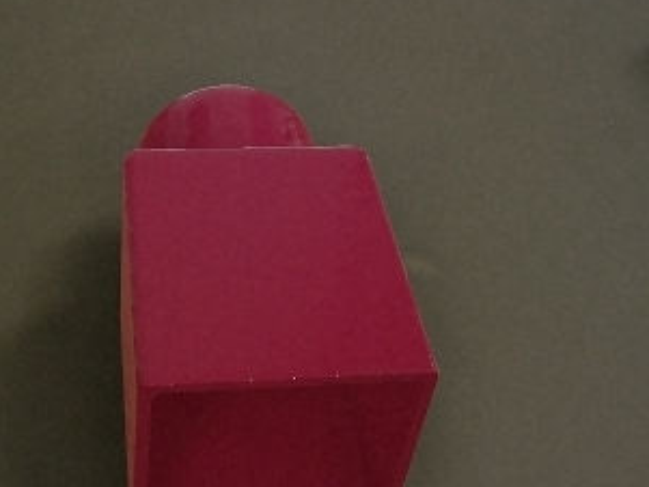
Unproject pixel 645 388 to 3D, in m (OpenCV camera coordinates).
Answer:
(0.046, 0.021, 0.160)

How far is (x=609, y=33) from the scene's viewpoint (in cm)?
23.0

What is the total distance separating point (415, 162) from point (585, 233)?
3.1 centimetres

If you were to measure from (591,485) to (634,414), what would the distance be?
0.015m

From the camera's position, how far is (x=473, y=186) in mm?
187

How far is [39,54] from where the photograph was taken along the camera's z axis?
7.74 inches

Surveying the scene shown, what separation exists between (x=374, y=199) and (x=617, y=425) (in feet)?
0.169

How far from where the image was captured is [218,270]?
12.0 centimetres

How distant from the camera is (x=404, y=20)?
0.730ft

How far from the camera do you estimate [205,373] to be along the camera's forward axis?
0.109 m

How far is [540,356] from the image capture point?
0.530ft

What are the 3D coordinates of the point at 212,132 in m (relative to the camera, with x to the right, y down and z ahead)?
(-0.015, -0.015, 0.141)

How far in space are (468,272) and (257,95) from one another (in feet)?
0.155

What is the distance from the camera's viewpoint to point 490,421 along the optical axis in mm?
152
